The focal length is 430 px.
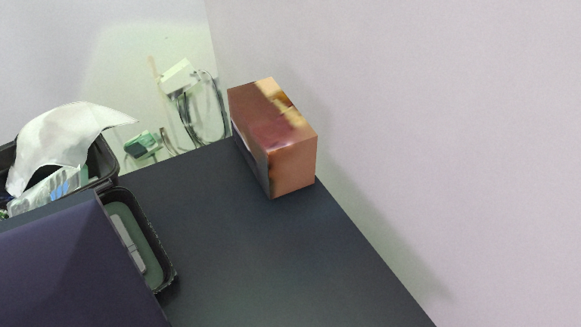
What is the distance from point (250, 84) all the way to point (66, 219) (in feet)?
1.86

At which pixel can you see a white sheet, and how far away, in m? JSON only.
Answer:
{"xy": [52, 141], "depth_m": 0.706}

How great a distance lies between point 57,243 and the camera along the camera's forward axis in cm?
36.0

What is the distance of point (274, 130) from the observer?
77.8cm

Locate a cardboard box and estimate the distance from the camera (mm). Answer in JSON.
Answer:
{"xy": [276, 140], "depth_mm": 760}

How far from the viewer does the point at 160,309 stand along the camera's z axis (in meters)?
0.52

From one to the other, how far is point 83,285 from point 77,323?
1.96 inches

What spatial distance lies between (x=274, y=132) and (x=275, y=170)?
0.07 m

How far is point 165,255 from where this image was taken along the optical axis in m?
0.65

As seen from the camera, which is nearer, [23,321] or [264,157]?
[23,321]

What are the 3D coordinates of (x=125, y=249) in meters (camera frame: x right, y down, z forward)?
(-0.163, 0.085, 0.425)

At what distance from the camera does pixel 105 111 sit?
0.77 metres

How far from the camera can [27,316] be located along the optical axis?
37.8cm

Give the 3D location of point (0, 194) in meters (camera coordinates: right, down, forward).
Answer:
(-0.500, 0.054, 0.739)

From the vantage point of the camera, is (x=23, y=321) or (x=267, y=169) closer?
(x=23, y=321)

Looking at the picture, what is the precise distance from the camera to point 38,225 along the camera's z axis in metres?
0.35

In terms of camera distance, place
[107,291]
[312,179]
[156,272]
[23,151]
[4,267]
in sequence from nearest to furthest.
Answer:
[4,267], [107,291], [156,272], [23,151], [312,179]

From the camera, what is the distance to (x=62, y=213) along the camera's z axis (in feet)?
1.17
